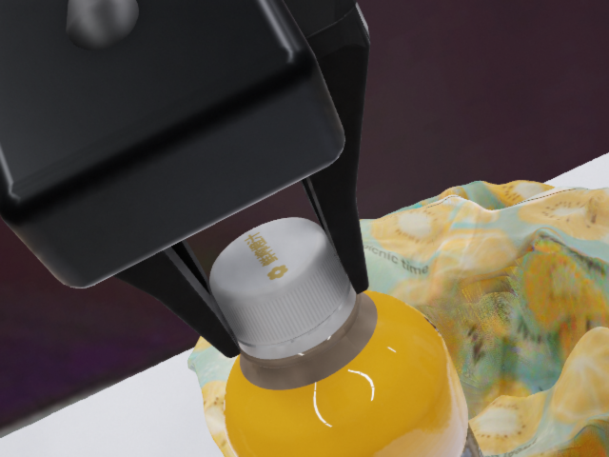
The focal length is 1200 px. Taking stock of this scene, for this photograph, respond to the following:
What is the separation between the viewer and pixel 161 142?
139 mm

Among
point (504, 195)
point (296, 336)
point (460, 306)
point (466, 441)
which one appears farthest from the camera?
point (504, 195)

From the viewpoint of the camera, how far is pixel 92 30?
0.146 m

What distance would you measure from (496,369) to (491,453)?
0.108 m

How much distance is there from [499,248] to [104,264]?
44.0 cm

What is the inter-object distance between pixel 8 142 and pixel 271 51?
0.033 meters

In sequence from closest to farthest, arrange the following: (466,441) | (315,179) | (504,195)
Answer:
1. (315,179)
2. (466,441)
3. (504,195)

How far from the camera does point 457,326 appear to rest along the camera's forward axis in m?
0.585

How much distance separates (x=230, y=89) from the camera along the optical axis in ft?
0.456

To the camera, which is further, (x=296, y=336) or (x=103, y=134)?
(x=296, y=336)

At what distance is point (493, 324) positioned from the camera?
583mm

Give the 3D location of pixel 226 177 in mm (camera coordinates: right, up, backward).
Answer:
(-10, 6, -148)

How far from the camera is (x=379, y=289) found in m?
0.585

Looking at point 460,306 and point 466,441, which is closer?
point 466,441

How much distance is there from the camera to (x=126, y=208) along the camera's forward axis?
0.475ft

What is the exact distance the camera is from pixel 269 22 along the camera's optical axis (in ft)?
0.466

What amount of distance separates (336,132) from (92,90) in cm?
3.1

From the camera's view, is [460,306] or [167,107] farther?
[460,306]

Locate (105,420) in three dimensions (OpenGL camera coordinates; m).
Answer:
(-0.120, -0.115, -0.721)

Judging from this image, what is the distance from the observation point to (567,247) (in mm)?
560

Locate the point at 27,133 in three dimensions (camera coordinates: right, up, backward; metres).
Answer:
(-0.033, 0.011, -0.143)

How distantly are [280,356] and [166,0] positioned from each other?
143 millimetres

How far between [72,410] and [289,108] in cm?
62.9
